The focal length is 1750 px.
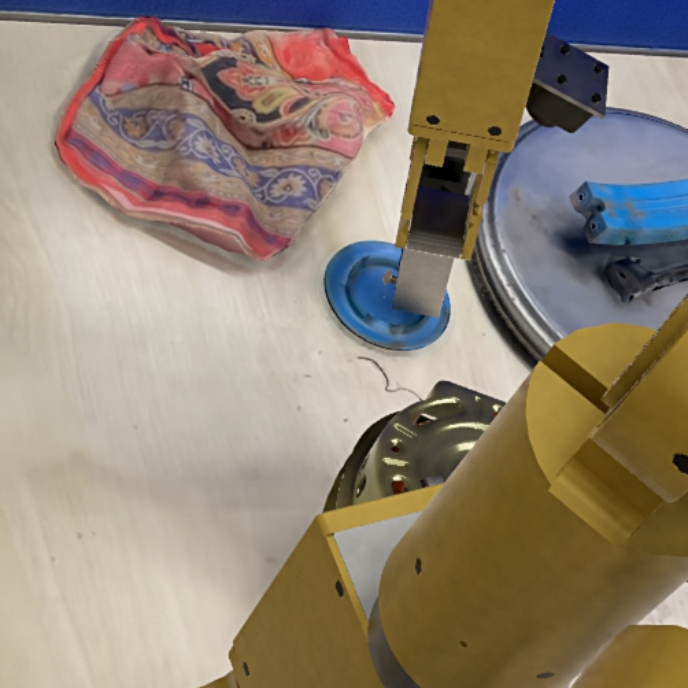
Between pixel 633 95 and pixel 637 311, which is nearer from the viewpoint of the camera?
pixel 637 311

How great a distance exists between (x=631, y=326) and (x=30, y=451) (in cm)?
39.8

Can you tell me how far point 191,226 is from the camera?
772 millimetres

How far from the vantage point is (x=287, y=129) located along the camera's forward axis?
0.809 meters

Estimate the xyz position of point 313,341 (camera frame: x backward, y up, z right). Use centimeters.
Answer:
(-77.9, 0.1, -1.4)

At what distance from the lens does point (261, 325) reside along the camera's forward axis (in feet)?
2.542

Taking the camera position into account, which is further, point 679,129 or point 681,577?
point 679,129

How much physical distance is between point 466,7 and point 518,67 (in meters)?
0.033

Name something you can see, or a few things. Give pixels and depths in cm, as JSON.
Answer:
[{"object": "red patterned cloth", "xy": [125, 130], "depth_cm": 80.6}]

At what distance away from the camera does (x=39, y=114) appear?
80.1 centimetres

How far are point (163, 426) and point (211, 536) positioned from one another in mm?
53

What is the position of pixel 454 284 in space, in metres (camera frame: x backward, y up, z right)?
(-0.826, 0.028, 0.052)

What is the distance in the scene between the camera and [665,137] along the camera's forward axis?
90.6 cm

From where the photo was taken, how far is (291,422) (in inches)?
29.55

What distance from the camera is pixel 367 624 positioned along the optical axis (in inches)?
16.65

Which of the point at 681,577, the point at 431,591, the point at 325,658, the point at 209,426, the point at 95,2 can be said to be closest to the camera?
the point at 681,577

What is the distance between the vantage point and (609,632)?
35.8cm

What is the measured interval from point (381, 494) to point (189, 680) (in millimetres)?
114
